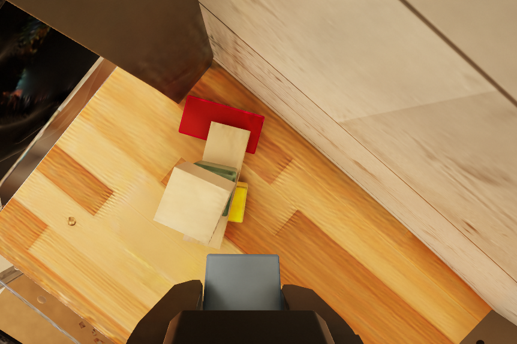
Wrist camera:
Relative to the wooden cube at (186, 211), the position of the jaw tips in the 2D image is lower.
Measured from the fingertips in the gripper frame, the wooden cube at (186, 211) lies 2.6 cm left, 2.6 cm up and 3.8 cm forward.
